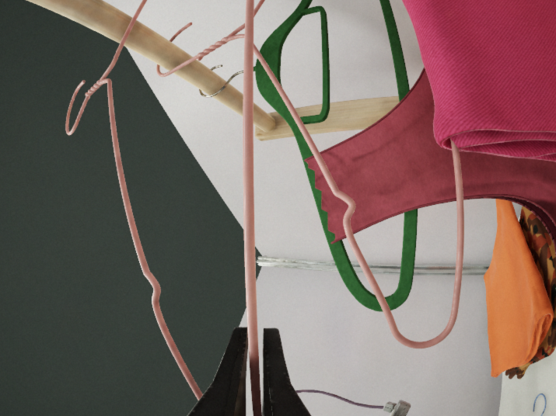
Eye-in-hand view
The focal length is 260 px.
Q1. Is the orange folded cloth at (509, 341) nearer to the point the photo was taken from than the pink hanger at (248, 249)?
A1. no

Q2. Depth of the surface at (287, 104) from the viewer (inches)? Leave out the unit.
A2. 5.3

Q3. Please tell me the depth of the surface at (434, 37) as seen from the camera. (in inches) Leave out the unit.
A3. 3.6

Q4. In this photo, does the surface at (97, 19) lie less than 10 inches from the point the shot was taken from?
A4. yes

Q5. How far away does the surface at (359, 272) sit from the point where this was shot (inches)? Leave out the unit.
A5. 34.8

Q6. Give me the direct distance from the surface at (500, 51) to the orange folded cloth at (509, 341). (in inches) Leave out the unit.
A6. 18.9

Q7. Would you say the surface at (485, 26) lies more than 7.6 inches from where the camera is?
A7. no

